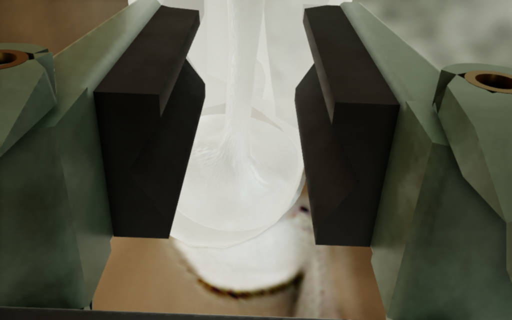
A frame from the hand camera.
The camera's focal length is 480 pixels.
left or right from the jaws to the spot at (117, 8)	Left
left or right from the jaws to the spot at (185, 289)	Left
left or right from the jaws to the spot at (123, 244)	Left
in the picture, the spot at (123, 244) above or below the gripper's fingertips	Below
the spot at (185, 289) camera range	16.5 cm
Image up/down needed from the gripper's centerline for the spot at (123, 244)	Down
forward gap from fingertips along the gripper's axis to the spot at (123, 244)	3.5 cm
